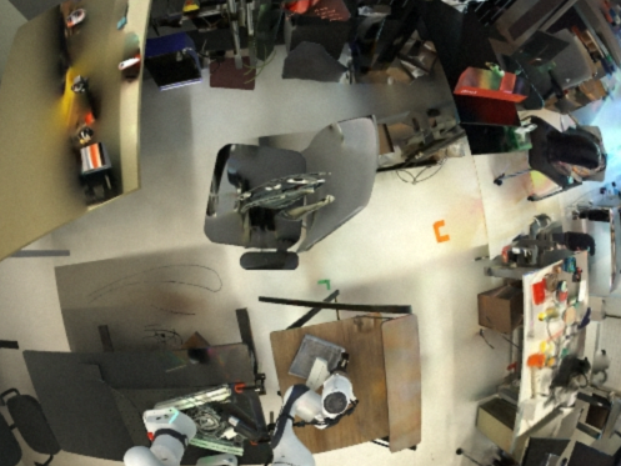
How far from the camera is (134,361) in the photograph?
93.4cm

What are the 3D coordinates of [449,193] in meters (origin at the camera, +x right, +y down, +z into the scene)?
(1.006, -0.289, 1.936)

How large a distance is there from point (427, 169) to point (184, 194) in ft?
5.447

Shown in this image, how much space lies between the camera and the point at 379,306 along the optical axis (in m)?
1.084

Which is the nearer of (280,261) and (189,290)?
(280,261)

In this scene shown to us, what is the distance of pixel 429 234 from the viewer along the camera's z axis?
74.74 inches

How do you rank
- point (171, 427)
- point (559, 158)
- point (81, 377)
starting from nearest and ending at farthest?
point (171, 427) < point (81, 377) < point (559, 158)

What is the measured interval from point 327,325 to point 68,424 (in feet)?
4.653

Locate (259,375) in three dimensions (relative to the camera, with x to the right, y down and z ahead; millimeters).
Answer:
(-202, 565, 1048)

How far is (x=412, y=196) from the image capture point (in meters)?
1.896

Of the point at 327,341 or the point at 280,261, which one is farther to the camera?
the point at 280,261

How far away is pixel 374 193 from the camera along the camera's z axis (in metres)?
1.862

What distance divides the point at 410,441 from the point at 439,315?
1082mm

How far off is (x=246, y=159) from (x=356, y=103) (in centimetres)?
102.5

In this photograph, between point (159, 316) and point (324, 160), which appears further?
point (159, 316)

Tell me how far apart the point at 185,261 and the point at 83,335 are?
1039 millimetres

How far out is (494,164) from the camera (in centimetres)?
201.0

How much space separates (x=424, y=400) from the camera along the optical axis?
1.842 meters

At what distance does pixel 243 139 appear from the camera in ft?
5.822

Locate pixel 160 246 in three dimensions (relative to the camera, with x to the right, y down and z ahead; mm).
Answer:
(-950, 88, 1677)

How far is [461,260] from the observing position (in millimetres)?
1924

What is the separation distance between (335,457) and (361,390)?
123.5 centimetres

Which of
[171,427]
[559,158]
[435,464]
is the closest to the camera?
[171,427]
